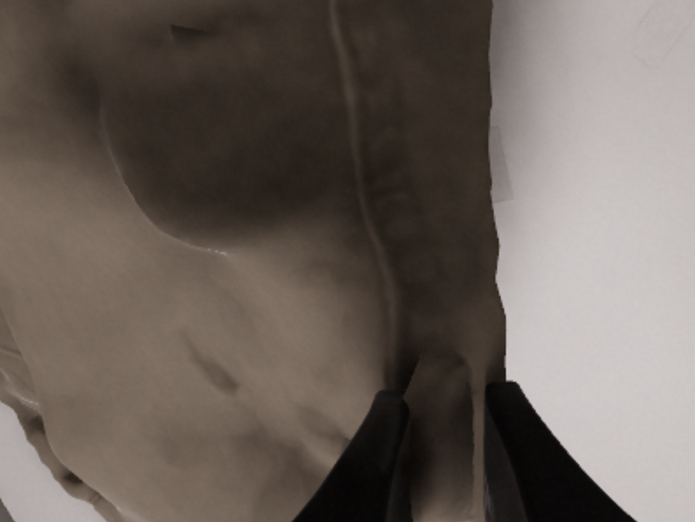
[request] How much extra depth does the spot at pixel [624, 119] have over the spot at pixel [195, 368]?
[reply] Around 10.2 centimeters
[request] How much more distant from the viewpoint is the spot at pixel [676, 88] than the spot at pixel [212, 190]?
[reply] Around 12.9 centimeters
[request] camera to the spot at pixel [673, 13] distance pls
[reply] Around 21.9 centimeters
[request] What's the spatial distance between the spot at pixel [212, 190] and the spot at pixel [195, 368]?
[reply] Around 4.9 centimeters
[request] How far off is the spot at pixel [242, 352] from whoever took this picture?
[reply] Around 13.4 centimeters
